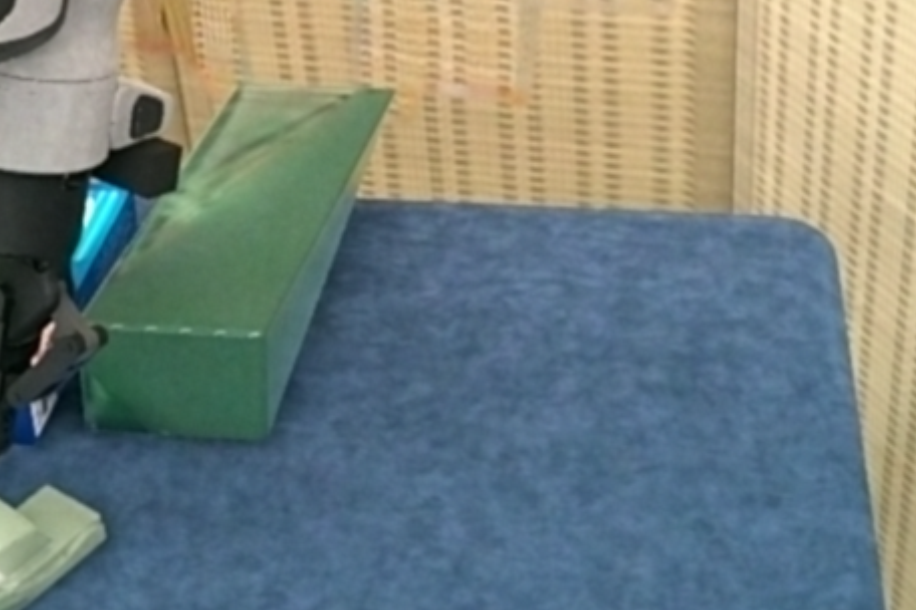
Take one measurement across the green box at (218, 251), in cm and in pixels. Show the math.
True span ≈ 11.6 cm
Edges: (142, 223), (321, 289)
Span in pixels = √((321 − 142)² + (289 − 223)²) = 191 px
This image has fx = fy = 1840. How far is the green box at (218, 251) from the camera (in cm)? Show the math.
Depth = focal length × true span ÷ span in pixels = 1840 × 11.6 ÷ 191 = 111.7 cm
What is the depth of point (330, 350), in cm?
114.8
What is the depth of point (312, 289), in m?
1.121
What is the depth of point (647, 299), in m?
1.175
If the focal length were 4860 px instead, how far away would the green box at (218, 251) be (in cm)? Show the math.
Depth = focal length × true span ÷ span in pixels = 4860 × 11.6 ÷ 191 = 295.2 cm
